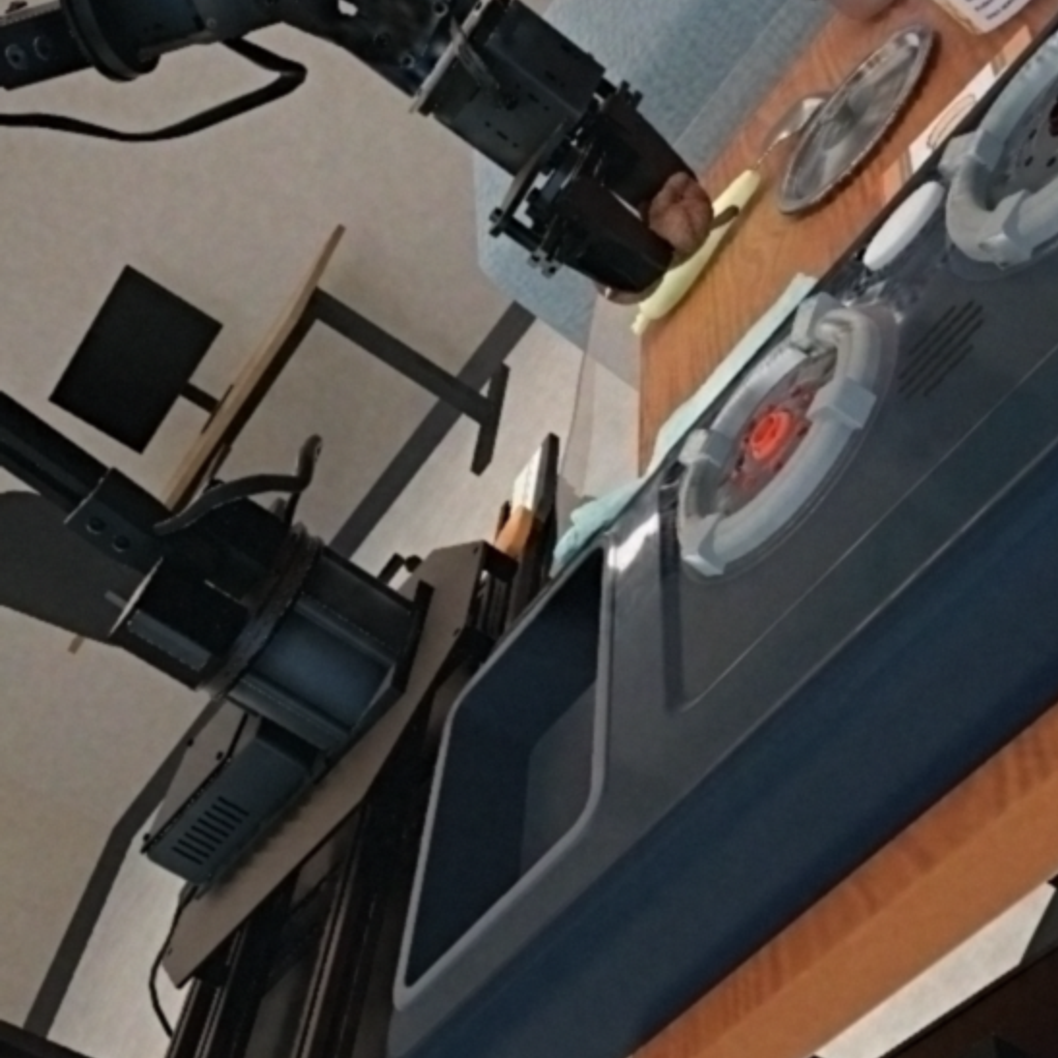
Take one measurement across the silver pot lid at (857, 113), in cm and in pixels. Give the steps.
Physical span ≈ 9.9 cm
Edge pixels: (779, 212), (928, 25)
Apparent span = √((928 − 779)² + (212 − 25)²) = 239 px
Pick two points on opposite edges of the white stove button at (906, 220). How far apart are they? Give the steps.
Physical span ≈ 3.0 cm
Edge pixels: (867, 266), (939, 183)
Apparent span = √((939 − 867)² + (266 − 183)²) = 110 px
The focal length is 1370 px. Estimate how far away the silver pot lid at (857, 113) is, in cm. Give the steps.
Depth = focal length × physical span ÷ apparent span = 1370 × 9.9 ÷ 239 = 56.7 cm
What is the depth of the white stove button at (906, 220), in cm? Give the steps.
Depth = focal length × physical span ÷ apparent span = 1370 × 3.0 ÷ 110 = 37.4 cm
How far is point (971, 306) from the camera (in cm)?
33.1
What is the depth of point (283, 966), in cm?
80.1
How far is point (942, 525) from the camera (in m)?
0.283
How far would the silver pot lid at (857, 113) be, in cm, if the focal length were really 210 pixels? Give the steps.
Depth = focal length × physical span ÷ apparent span = 210 × 9.9 ÷ 239 = 8.7 cm
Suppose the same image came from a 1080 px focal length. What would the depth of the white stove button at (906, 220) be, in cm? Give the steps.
Depth = focal length × physical span ÷ apparent span = 1080 × 3.0 ÷ 110 = 29.5 cm
